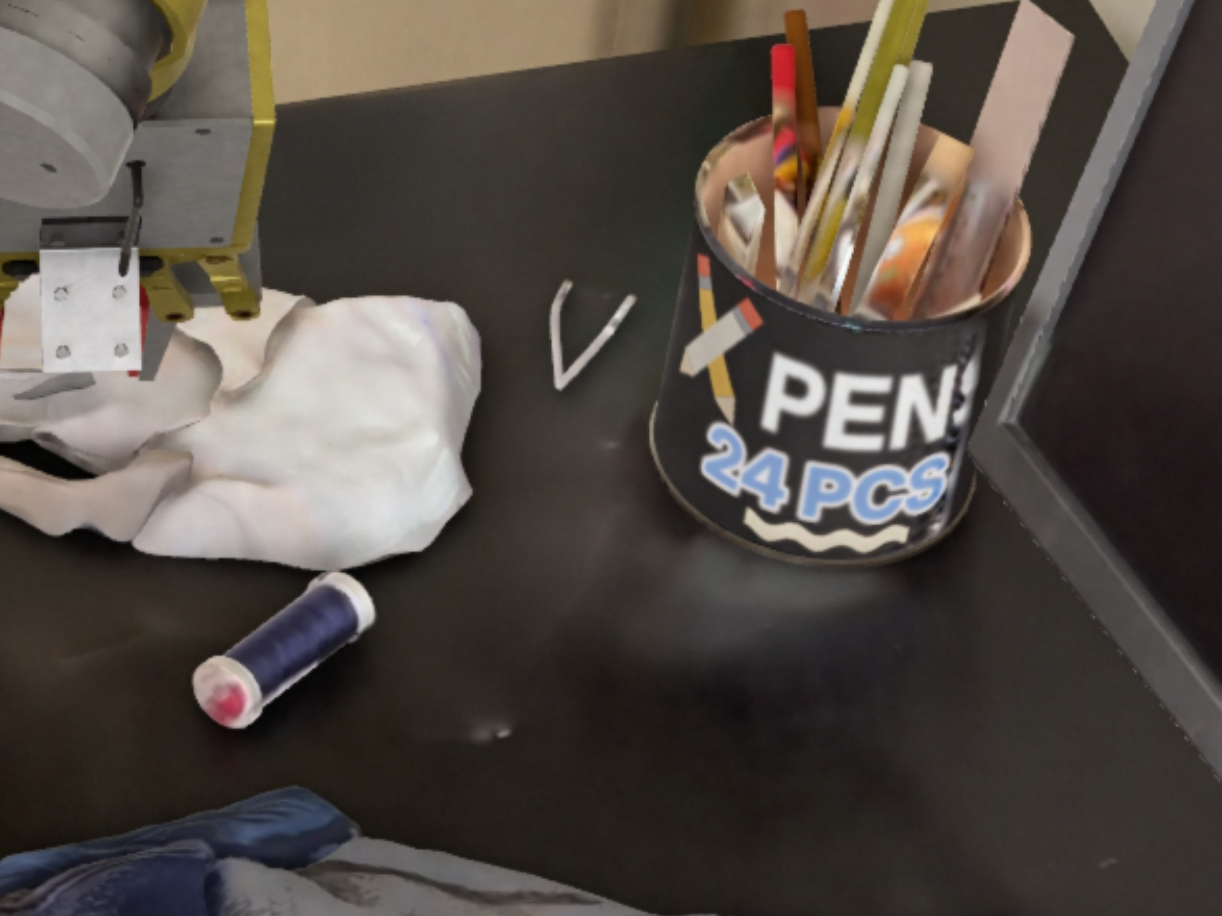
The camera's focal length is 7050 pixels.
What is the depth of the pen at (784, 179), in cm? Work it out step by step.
Real size ≈ 6.9 cm
Edge pixels: (784, 44), (784, 272)
Size in pixels = 272 − 44 = 228 px
Distance from the camera = focal length × real size ÷ size in pixels = 7050 × 6.9 ÷ 228 = 213.4 cm
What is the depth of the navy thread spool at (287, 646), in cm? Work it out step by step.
Real size ≈ 6.2 cm
Edge pixels: (204, 710), (364, 589)
Size in pixels = √((364 − 204)² + (710 − 589)²) = 201 px
Distance from the camera = focal length × real size ÷ size in pixels = 7050 × 6.2 ÷ 201 = 217.5 cm
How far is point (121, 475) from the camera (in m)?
2.09
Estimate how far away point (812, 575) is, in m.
2.13
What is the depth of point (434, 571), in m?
2.11
